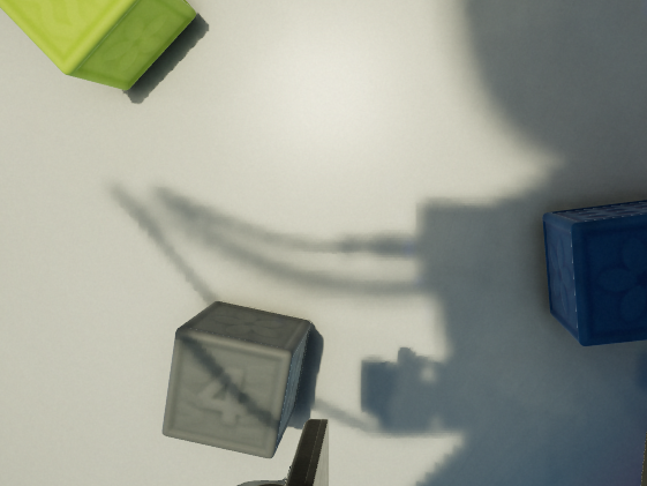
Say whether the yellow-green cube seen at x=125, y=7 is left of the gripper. Yes
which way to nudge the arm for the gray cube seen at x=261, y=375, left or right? Left
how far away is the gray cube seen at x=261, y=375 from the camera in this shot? Approximately 25.1 cm
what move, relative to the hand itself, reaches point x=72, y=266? Left: 19.8 cm, up: 2.4 cm, forward: 14.0 cm
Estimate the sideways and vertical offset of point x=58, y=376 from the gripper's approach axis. Left: 21.3 cm, down: 4.0 cm
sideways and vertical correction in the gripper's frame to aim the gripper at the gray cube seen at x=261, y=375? Left: 8.3 cm, down: 1.5 cm
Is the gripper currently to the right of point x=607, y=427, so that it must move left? No
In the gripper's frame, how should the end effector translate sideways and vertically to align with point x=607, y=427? Right: 9.3 cm, down: 6.1 cm
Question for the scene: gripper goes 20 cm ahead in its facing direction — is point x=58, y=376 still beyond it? No
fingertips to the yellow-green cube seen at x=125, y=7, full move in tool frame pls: Left: 13.3 cm, up: 14.1 cm, forward: 8.3 cm
